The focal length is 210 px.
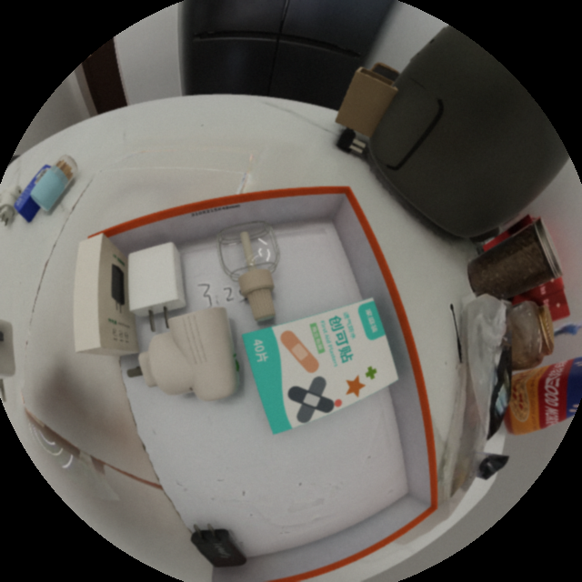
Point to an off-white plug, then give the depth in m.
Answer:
[169, 360], 0.102 m

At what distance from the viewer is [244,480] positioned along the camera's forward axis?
0.12m

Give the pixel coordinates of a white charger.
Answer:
(162, 279)

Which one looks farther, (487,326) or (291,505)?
(487,326)

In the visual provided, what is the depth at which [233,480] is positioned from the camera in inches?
4.58

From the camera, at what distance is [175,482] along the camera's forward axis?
10.4 centimetres

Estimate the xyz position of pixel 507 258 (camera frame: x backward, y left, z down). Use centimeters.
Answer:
(-17.2, -28.1, -4.2)

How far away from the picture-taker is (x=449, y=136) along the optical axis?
130mm

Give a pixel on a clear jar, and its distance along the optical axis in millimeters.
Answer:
(505,278), 180 millimeters

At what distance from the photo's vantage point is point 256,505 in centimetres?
11.1

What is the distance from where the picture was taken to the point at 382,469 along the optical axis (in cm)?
13.8

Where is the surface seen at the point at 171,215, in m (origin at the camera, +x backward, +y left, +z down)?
(-0.131, 0.086, -0.054)

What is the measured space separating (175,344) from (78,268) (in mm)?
91

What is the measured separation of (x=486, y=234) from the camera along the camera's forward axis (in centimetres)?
23.7

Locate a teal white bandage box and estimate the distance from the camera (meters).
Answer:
(327,382), 0.127 meters

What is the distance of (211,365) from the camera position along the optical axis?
0.343ft

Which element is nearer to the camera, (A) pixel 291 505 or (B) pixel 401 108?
(A) pixel 291 505

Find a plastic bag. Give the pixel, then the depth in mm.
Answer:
[494,376], 156 mm

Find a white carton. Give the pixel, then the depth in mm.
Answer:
(94, 322), 87 mm

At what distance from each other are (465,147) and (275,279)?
0.23m

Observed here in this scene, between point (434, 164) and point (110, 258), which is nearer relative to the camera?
point (110, 258)

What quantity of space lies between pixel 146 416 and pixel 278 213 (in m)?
0.20

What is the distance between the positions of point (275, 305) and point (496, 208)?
27.7cm
